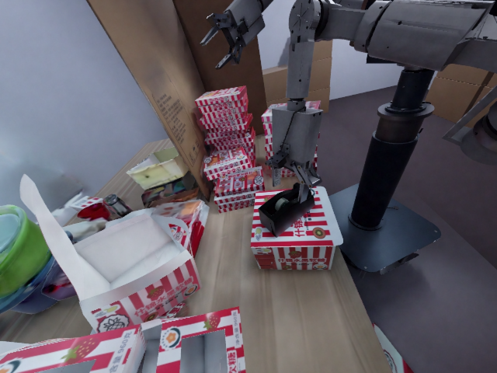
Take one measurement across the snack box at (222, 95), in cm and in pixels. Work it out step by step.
Physical size ≈ 22.9 cm
Endpoints: (194, 100), (246, 92)
Size in the image = √((246 - 194)² + (100 - 92)²) = 53 px
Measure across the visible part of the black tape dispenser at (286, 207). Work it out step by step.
Physical size ≈ 9.2 cm
Endpoints: (275, 194), (297, 220)
Size in the image = √((297 - 275)² + (220 - 194)²) = 34 px
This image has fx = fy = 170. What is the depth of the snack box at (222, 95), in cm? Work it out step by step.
Distance = focal length · physical size / size in the image = 170 · 22.9 / 53 = 73.5 cm
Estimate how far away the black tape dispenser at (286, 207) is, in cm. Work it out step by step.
Distance = focal length · physical size / size in the image = 170 · 9.2 / 34 = 46.0 cm
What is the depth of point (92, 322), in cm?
30.7
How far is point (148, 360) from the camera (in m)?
0.350
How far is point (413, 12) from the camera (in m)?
0.185
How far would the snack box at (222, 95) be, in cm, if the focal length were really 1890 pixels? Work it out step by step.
Distance = focal length · physical size / size in the image = 1890 · 22.9 / 53 = 816.6 cm
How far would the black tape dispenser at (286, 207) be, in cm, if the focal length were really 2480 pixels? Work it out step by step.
Distance = focal length · physical size / size in the image = 2480 · 9.2 / 34 = 671.1 cm
